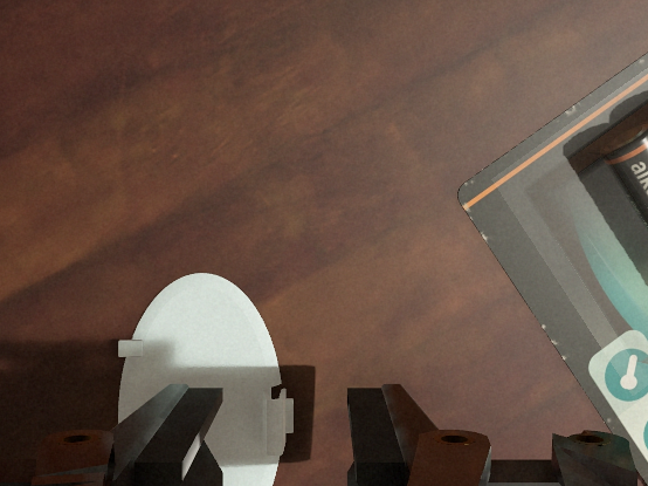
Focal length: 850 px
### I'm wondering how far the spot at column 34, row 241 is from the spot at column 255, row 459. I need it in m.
0.072

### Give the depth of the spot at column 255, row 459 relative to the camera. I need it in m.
0.205

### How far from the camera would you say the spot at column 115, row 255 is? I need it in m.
0.197

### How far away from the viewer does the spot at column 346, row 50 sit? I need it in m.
0.199

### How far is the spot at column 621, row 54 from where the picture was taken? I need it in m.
0.208

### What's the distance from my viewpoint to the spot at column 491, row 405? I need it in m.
0.213

